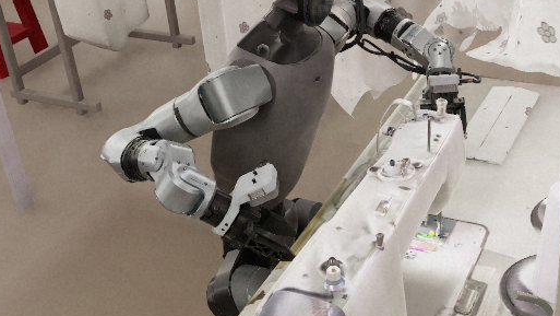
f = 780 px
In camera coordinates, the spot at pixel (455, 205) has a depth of 1308 mm.
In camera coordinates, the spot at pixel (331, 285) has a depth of 813 mm.
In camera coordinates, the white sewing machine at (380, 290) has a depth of 870 mm.
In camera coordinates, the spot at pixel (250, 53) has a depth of 1169 mm.
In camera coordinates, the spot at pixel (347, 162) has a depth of 2955 mm.
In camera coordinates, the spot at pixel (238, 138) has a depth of 1230 mm.
